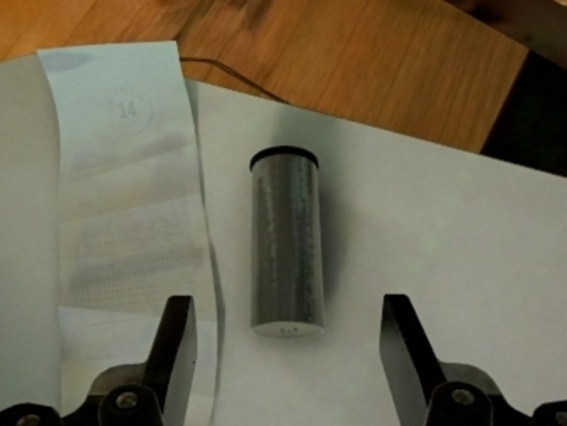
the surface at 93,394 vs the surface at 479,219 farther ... surface at 479,219
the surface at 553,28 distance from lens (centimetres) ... 35
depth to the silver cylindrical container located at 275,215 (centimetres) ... 23
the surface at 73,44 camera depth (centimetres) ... 129
